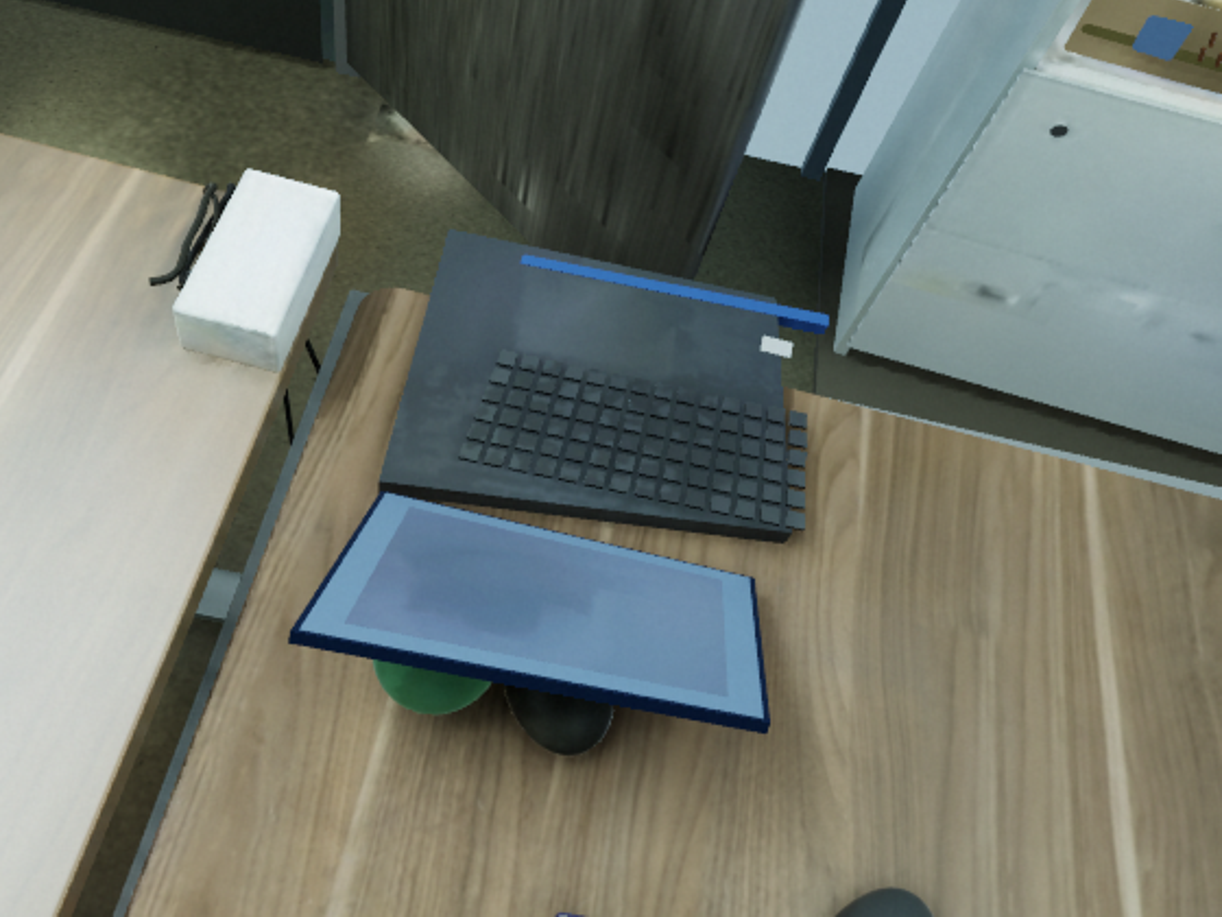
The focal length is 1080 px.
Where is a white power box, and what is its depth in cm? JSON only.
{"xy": [219, 306], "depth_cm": 72.5}
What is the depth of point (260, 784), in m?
0.646
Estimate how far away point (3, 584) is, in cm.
65.0
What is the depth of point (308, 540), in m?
0.737
